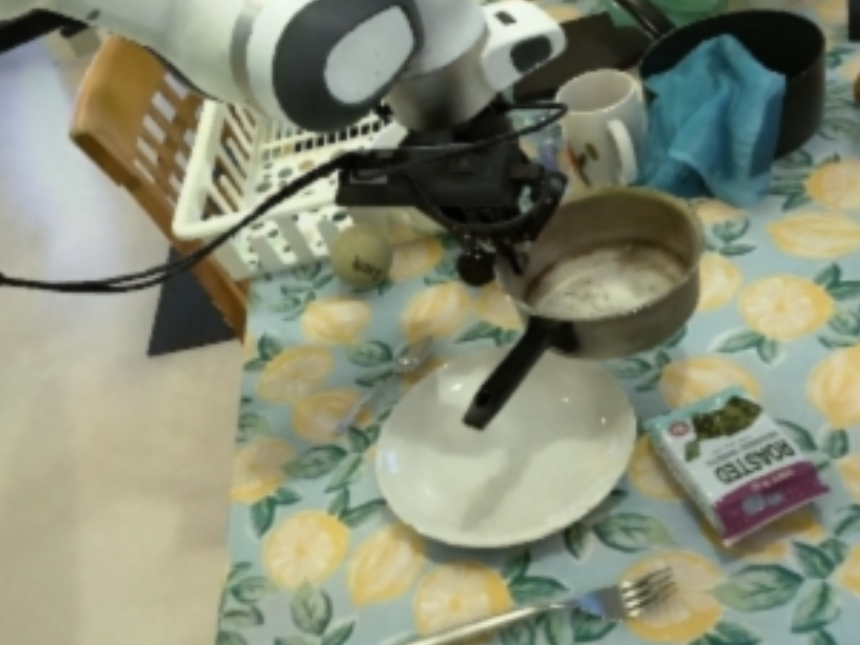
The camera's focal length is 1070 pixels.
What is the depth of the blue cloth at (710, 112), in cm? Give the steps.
Actual size: about 16.2 cm
Endpoints: (697, 197), (723, 34)
Size in pixels = sqrt((723 - 697)^2 + (197 - 34)^2) = 165 px
Depth = focal length * actual size / size in pixels = 1070 * 16.2 / 165 = 105.1 cm
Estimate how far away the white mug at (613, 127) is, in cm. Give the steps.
Actual size: about 7.9 cm
Endpoints: (564, 135), (642, 123)
Size in pixels = sqrt((642 - 564)^2 + (135 - 123)^2) = 79 px
Depth = focal length * actual size / size in pixels = 1070 * 7.9 / 79 = 107.0 cm
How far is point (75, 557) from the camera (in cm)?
204.4
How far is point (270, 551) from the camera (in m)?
0.913
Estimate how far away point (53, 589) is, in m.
2.000
